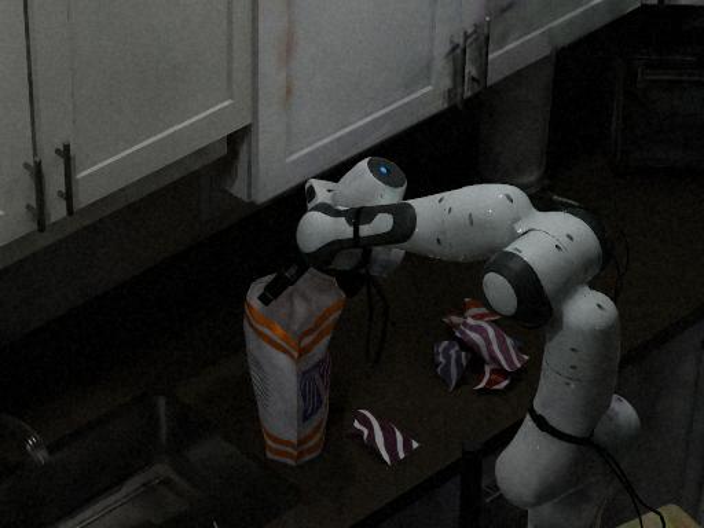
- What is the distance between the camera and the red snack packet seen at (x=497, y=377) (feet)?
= 15.3
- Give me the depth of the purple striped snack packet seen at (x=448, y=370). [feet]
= 15.4
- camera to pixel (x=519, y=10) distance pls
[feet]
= 15.1
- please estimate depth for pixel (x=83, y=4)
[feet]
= 12.7
